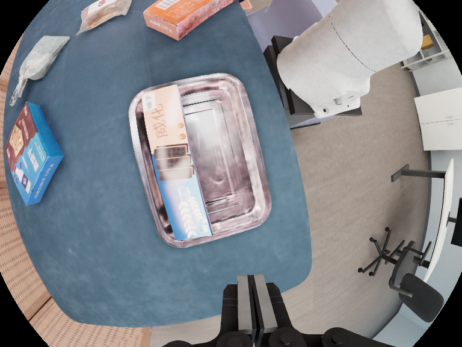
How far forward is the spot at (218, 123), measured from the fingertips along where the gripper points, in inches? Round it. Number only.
8
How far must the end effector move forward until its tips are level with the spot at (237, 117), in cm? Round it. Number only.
20
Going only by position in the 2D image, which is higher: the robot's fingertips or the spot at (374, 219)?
The spot at (374, 219).
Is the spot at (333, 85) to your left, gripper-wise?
No.
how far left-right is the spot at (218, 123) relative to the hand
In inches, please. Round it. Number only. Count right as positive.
-1
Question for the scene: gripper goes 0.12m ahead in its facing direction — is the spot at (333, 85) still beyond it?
Yes.
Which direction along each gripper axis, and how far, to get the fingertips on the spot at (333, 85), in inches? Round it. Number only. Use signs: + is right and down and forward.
6, -7, 6
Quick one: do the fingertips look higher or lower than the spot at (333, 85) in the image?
Lower.
